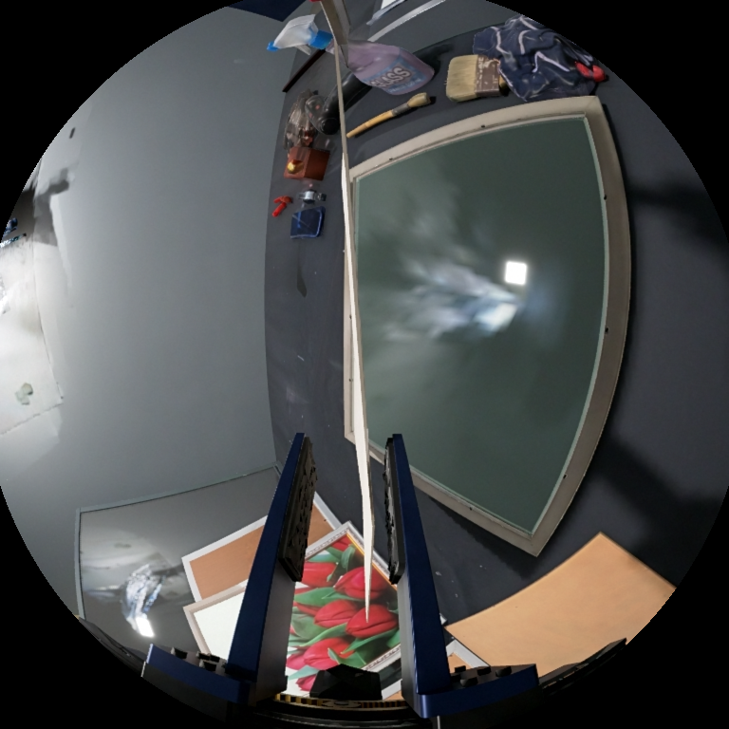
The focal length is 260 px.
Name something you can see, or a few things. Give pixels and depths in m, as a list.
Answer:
- purple spray bottle (365, 65): 0.193 m
- green glass pane (473, 226): 0.234 m
- small thin paintbrush (423, 101): 0.218 m
- wide brush (472, 87): 0.163 m

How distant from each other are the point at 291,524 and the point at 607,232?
27.1cm

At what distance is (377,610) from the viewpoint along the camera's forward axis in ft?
1.261

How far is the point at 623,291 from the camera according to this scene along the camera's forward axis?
13.0cm

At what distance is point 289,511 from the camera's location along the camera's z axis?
0.226 feet

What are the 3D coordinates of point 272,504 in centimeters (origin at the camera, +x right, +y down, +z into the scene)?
(-2.8, 4.3, 7.0)

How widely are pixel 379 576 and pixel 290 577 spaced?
0.564 metres

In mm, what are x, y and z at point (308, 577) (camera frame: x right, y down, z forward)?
(-126, 485, 457)

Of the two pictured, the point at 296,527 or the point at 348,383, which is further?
the point at 348,383

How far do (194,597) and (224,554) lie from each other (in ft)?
0.574

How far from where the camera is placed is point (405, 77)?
205 mm

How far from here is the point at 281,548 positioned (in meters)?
0.058

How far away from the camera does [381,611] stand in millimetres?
382

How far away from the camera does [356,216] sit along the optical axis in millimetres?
377

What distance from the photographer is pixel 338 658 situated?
29.1cm

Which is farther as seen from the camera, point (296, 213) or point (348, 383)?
point (296, 213)

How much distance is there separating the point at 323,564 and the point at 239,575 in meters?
0.248
